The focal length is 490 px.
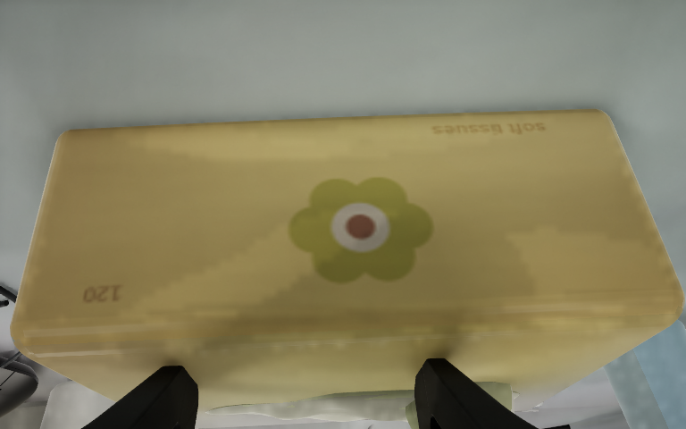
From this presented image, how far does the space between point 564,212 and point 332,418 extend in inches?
3.46

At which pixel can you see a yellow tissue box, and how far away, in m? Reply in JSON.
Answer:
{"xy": [333, 290], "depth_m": 0.091}

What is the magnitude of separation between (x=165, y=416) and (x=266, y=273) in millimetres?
31

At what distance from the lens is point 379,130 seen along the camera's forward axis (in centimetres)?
10.8

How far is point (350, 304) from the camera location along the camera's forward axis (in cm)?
9.0

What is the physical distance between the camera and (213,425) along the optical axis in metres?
0.161

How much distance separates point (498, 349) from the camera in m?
0.101

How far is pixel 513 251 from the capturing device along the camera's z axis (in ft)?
0.310

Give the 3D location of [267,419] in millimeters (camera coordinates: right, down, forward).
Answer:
(-24, 64, 155)

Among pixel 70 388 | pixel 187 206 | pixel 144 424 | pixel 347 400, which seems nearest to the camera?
pixel 144 424

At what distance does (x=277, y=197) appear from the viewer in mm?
100

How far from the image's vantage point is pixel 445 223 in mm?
97

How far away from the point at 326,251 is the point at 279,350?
0.82 inches

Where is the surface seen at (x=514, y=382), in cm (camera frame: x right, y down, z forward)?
(4.4, 4.3, 12.6)

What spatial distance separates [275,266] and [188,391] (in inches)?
1.41

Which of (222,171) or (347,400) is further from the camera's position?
(347,400)

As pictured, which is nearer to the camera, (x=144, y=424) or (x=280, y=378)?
(x=144, y=424)

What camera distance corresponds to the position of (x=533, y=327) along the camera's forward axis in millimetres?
92
